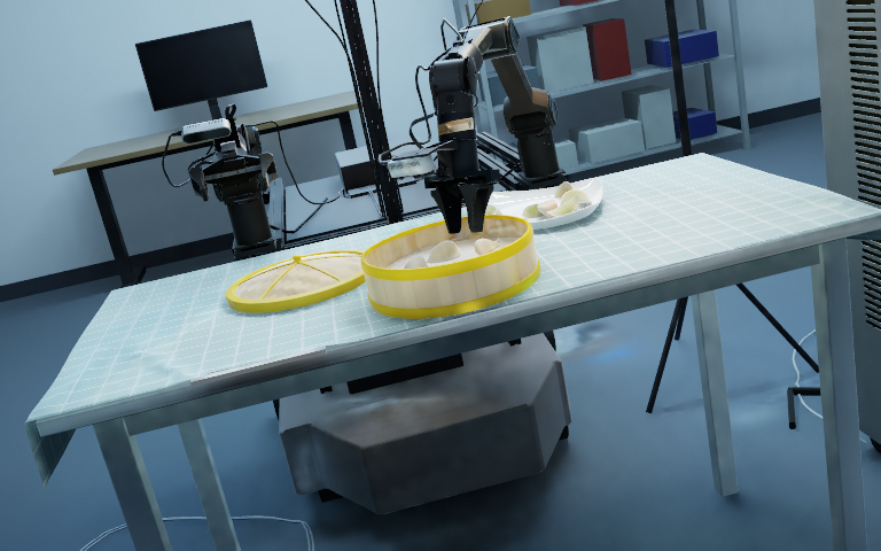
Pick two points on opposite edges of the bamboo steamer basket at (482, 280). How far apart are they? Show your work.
Actual span ~ 24.5 cm
Edge pixels: (367, 285), (535, 249)
Span in the image = sqrt((535 - 367)**2 + (285 - 249)**2) = 172 px
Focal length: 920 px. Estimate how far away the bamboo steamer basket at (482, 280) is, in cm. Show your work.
Depth = focal length * actual span / span in the image = 920 * 24.5 / 172 = 131.0 cm
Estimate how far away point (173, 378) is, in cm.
122.3
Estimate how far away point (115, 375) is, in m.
1.29
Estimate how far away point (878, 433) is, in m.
1.97
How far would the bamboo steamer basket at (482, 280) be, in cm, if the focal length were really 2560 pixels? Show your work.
Depth = focal length * actual span / span in the image = 2560 * 24.5 / 172 = 364.7 cm
